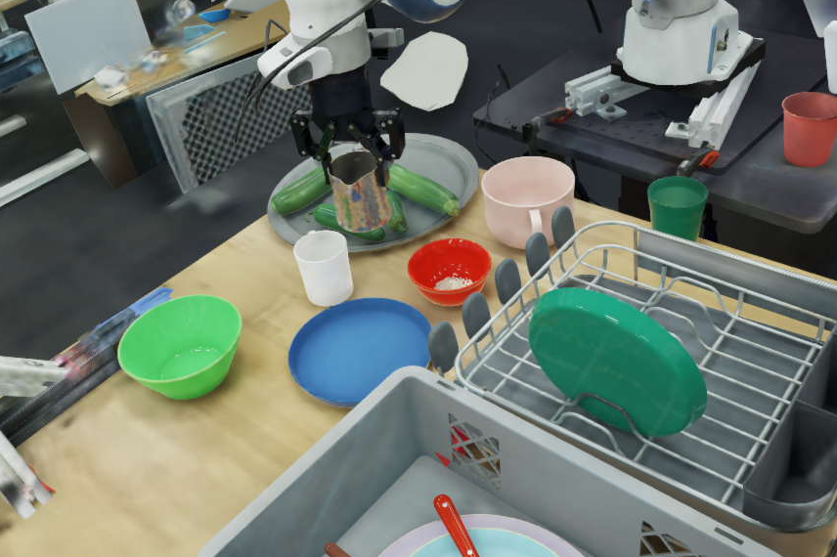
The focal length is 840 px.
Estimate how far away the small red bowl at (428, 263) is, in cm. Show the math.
True size ≈ 10.9 cm
Edge pixels: (418, 291), (483, 247)
Apparent size = √((483 - 418)² + (291 - 247)²) = 78 px
Depth = focal length · true size / apparent size = 840 · 10.9 / 78 = 117.4 cm
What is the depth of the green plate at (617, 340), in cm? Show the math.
True size ≈ 17.6 cm
Edge pixels: (530, 318), (706, 405)
Apparent size = √((706 - 530)² + (405 - 318)²) = 196 px
Depth = focal length · true size / apparent size = 840 · 17.6 / 196 = 75.4 cm
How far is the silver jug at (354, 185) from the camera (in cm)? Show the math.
True size ≈ 10.9 cm
Edge pixels: (344, 153), (370, 230)
Apparent size = √((370 - 344)² + (230 - 153)²) = 81 px
Depth = focal length · true size / apparent size = 840 · 10.9 / 81 = 113.0 cm
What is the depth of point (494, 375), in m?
0.974
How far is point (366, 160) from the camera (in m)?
1.118
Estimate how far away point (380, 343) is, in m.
1.076
